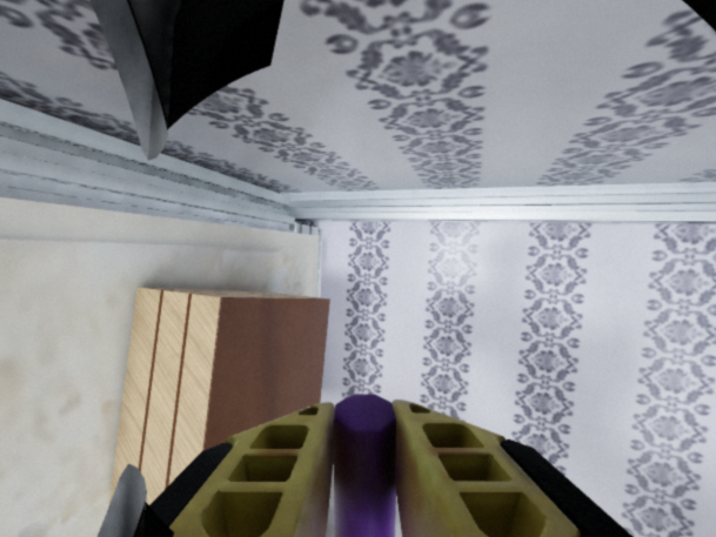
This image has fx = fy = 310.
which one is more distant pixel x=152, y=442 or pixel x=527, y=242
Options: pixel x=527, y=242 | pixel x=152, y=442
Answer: pixel x=527, y=242
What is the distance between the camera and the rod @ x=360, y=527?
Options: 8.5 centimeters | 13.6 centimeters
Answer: 8.5 centimeters
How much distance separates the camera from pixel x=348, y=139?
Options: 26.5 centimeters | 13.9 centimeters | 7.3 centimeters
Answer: 26.5 centimeters
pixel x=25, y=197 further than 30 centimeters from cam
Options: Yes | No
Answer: No
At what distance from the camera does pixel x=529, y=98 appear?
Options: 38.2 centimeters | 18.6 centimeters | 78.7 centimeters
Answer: 18.6 centimeters
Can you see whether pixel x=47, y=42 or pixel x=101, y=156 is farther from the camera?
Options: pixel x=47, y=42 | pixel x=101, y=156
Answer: pixel x=101, y=156
